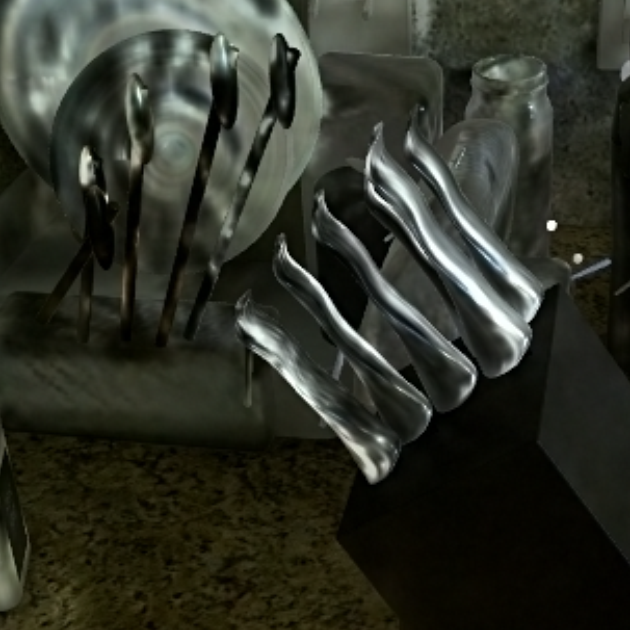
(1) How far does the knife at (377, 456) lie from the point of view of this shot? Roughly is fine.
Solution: 59 cm.
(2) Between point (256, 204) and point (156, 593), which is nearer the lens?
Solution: Point (156, 593).
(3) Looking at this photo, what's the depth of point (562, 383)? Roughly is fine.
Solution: 57 cm.
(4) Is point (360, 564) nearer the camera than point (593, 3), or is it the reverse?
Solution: Point (360, 564).
